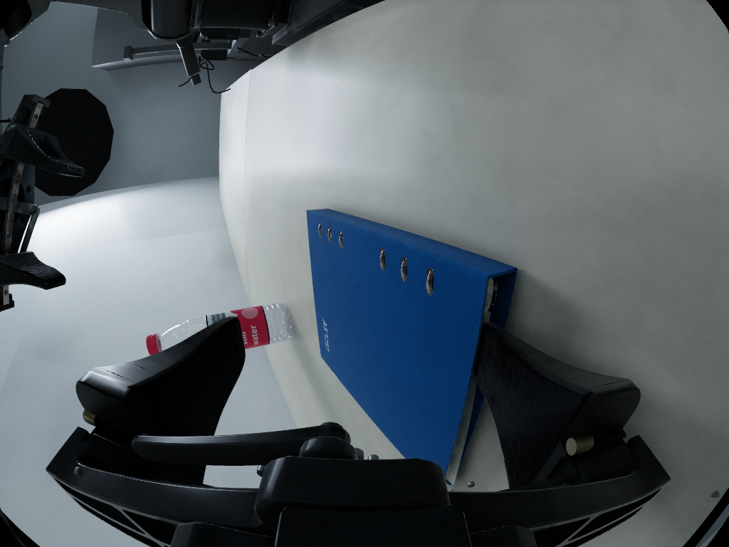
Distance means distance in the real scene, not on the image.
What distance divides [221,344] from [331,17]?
0.270 meters

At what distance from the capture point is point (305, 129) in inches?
11.55

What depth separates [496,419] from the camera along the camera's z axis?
96mm

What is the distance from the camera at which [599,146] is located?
0.073 meters

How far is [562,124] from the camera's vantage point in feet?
0.271

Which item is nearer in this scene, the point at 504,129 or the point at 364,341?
the point at 504,129

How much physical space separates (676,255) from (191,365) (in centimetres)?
15.2

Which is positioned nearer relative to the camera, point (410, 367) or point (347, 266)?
point (410, 367)

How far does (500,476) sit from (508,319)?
92mm

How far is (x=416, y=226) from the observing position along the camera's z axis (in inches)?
6.54

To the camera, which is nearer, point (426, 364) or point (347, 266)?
point (426, 364)

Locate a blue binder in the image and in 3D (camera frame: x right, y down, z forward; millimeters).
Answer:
(385, 330), at (12, 33, 175)

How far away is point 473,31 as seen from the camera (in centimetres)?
10.2

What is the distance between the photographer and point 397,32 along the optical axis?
0.475 feet

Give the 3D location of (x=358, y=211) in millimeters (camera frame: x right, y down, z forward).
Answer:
(-4, -46, 221)

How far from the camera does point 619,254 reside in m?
0.074

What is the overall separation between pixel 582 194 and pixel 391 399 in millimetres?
161

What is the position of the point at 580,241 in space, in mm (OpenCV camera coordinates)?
(76, -11, 87)
